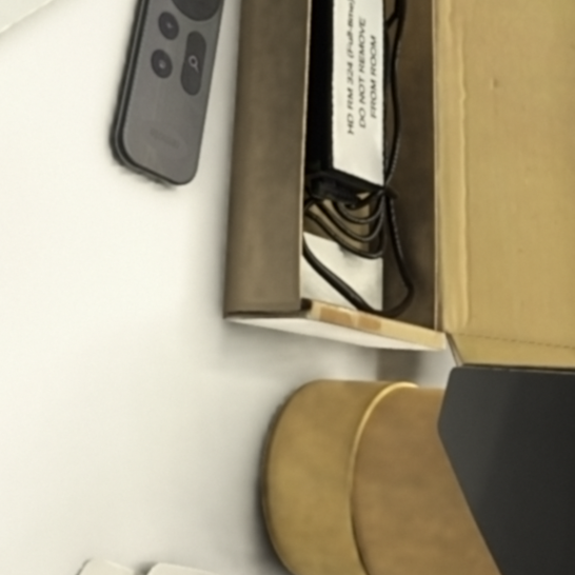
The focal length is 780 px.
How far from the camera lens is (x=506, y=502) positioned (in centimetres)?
9.8

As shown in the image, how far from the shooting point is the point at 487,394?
0.328ft

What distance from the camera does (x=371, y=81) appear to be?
1.290 feet

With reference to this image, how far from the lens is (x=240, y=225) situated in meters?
0.369

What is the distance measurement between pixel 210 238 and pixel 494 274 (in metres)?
0.175

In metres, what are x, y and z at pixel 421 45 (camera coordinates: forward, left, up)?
(0.466, -0.078, 0.143)

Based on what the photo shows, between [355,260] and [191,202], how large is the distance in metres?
0.114

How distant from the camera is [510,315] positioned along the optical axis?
46.1 cm

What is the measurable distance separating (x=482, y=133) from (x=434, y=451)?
0.207 metres

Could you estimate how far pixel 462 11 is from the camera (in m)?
0.476

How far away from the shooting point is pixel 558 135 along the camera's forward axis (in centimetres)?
49.0

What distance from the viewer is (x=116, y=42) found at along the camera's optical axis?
32.2 cm

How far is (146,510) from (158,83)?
0.176 metres

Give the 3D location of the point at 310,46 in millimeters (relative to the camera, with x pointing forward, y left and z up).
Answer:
(379, -12, 118)

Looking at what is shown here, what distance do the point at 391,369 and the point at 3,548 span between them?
0.858 feet

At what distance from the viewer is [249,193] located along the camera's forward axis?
1.210 feet

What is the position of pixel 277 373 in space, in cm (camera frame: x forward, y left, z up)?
(39.9, 0.7, -4.0)
